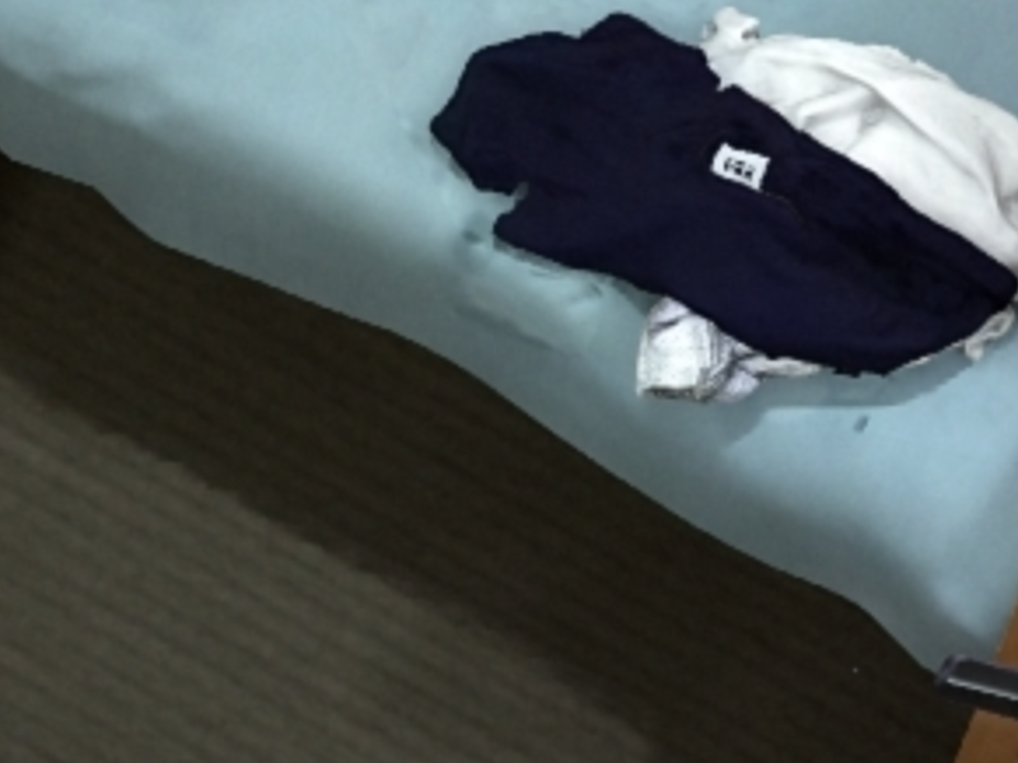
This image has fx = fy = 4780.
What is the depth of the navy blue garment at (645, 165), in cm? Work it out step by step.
Real size: about 55.4 cm
Endpoints: (458, 77), (982, 325)
Size in the image = sqrt((982 - 458)^2 + (325 - 77)^2) = 580 px
Distance from the camera = focal length * real size / size in the image = 4780 * 55.4 / 580 = 456.6 cm
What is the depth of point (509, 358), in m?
4.692
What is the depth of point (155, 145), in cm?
467.1
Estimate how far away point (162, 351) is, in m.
5.379
